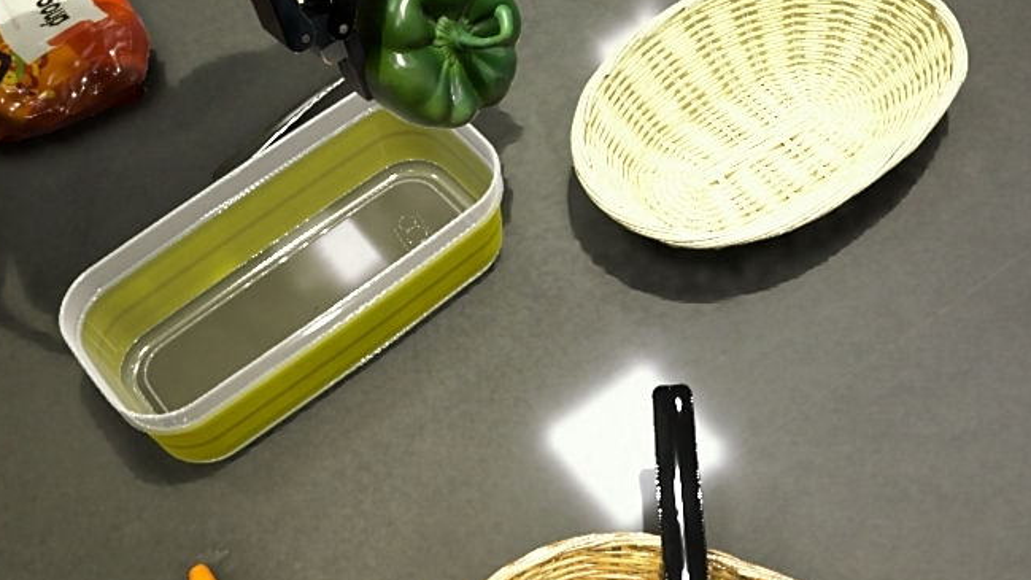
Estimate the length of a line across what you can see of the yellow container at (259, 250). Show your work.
Real size ≈ 24.4 cm
Edge pixels: (107, 398), (484, 137)
Apparent size = √((484 − 107)² + (398 − 137)²) = 459 px
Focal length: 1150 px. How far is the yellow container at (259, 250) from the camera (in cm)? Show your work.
Distance = focal length × real size / apparent size = 1150 × 24.4 / 459 = 61.1 cm
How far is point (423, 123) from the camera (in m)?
0.544
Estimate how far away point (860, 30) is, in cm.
68.1
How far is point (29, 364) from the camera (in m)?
0.660
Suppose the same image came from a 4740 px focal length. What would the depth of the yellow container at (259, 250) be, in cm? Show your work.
Distance = focal length × real size / apparent size = 4740 × 24.4 / 459 = 252.0 cm
